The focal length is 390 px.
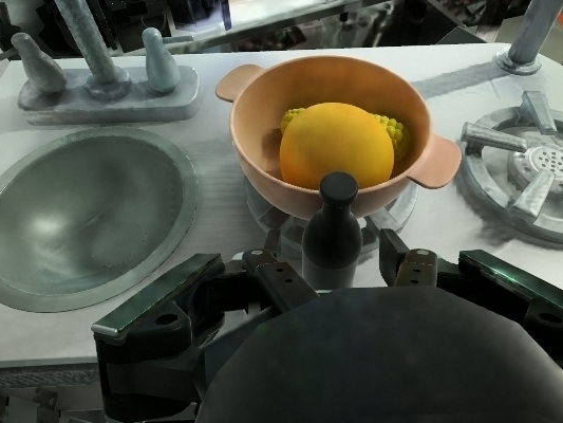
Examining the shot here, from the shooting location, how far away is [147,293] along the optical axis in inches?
4.68

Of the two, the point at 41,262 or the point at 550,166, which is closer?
the point at 550,166

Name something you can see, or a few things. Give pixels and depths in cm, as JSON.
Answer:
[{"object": "toy stove", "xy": [533, 161], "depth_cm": 29.4}, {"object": "black bottle", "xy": [333, 249], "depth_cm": 18.7}, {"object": "tap spout", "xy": [82, 36], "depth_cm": 31.0}, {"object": "sink basin", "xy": [78, 245], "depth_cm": 34.4}, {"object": "tap knob", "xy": [166, 65], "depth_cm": 33.1}]

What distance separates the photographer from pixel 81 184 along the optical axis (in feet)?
1.171

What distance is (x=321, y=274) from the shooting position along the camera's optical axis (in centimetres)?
20.5

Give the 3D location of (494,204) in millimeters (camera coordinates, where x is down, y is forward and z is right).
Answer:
(-5, 275, 153)

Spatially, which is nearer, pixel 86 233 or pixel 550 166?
pixel 550 166

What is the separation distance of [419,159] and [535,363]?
169 millimetres

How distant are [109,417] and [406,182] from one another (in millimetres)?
171

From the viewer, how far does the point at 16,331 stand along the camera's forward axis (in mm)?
250

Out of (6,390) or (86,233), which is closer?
(86,233)

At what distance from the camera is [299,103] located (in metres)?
0.285

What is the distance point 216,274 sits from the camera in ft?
0.470

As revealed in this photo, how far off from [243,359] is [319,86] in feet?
0.800

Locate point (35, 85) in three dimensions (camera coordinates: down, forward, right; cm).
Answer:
(-10.7, 34.1, -20.7)

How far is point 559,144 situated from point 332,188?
0.865 ft

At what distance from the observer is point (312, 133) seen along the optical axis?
0.208 metres

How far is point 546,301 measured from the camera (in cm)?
11.0
